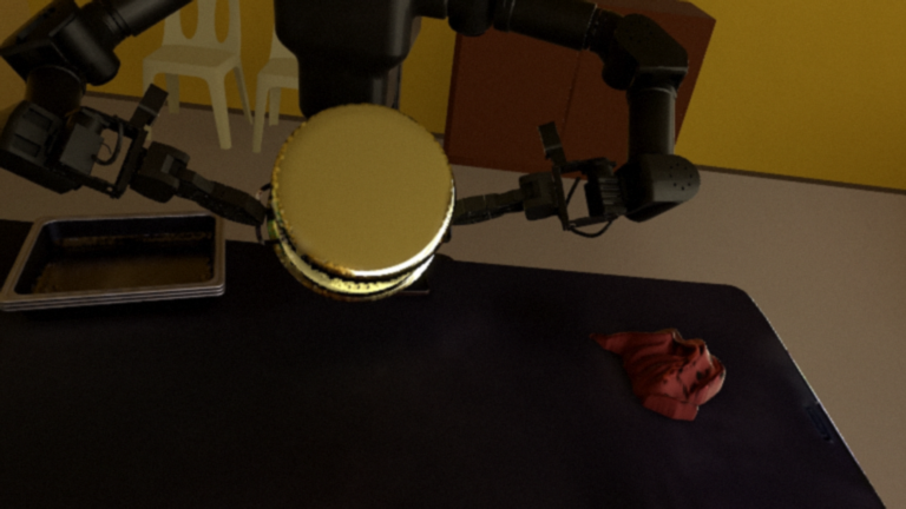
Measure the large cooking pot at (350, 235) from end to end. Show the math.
True size: about 24.7 cm
Opposite edges: (285, 141), (430, 261)
Apparent size = sqrt((430 - 285)^2 + (261 - 141)^2) = 188 px
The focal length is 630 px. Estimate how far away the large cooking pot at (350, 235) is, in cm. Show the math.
Depth = focal length * true size / apparent size = 630 * 24.7 / 188 = 82.8 cm
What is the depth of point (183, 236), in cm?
122.5
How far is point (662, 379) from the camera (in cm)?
100.7
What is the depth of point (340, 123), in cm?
83.8
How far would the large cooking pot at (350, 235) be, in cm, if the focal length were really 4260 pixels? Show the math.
Depth = focal length * true size / apparent size = 4260 * 24.7 / 188 = 559.7 cm
